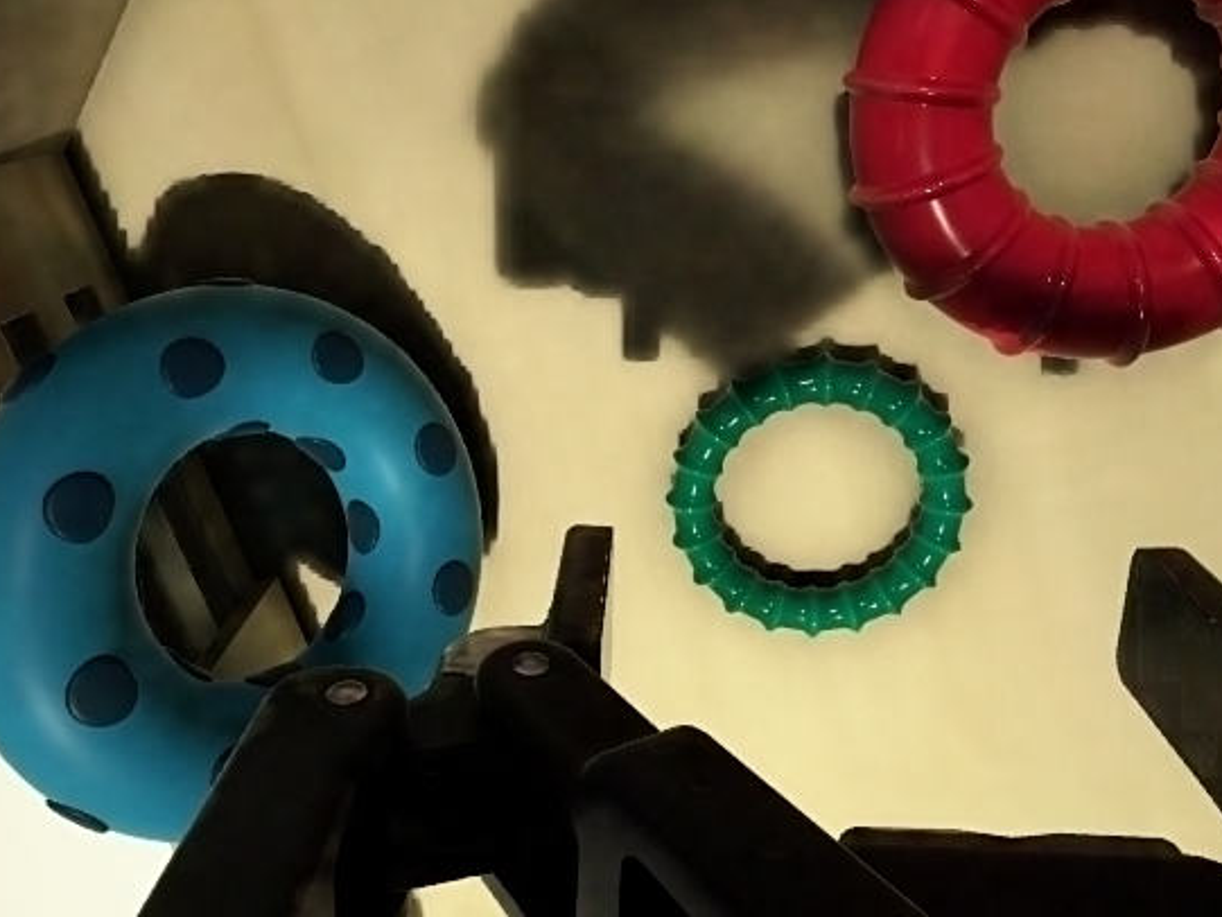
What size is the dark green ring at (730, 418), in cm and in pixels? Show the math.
Real span ~ 5.9 cm
Opposite edges: (687, 553), (952, 435)
Apparent span = sqrt((952 - 687)**2 + (553 - 435)**2) = 290 px
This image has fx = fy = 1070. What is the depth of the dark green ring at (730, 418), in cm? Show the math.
Distance = focal length * real span / apparent span = 1070 * 5.9 / 290 = 21.8 cm
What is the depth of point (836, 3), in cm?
20.2
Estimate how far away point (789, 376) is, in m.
0.215
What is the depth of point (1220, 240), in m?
0.189
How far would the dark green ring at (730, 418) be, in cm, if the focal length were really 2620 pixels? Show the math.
Distance = focal length * real span / apparent span = 2620 * 5.9 / 290 = 53.3 cm
